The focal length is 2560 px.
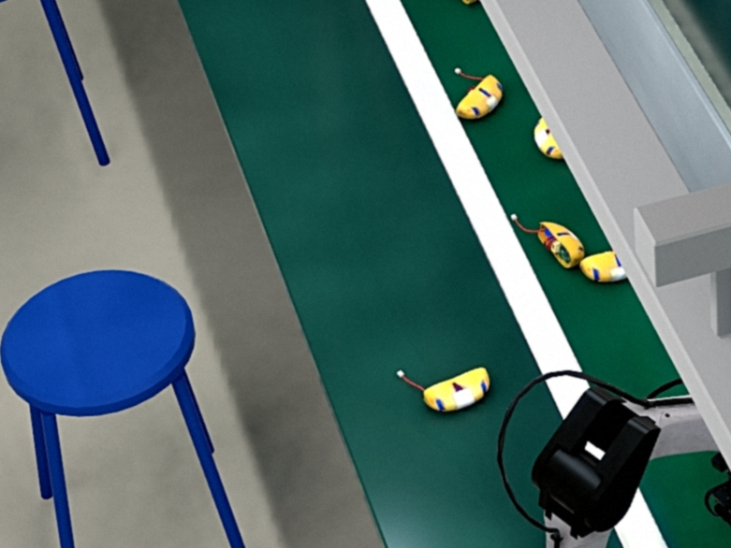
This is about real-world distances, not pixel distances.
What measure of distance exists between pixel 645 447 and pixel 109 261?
7.281ft

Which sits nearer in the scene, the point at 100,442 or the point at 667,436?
the point at 667,436

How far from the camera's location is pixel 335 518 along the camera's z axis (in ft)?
13.74

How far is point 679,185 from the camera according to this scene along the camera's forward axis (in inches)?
68.65

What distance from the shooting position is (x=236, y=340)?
452.2 cm

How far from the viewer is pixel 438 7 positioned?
3.94 metres

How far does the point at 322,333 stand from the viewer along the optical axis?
3.43 metres

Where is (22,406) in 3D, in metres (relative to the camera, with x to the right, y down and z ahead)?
(-0.598, 0.231, 4.457)

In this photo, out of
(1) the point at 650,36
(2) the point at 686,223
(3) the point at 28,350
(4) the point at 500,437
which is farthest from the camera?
(3) the point at 28,350

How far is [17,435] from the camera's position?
14.458 feet

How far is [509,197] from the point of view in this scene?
11.817 ft

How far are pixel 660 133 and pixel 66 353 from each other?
5.372ft

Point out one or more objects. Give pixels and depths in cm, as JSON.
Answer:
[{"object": "white rail", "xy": [406, 48], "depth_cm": 385.8}, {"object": "yellow shell", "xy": [489, 101], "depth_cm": 373.2}]

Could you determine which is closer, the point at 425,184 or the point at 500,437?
the point at 500,437

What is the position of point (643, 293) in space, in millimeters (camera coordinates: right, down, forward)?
(184, 13, 1690)

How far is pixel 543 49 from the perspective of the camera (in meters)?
1.87

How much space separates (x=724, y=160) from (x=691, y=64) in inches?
60.74

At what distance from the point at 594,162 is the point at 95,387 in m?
2.13
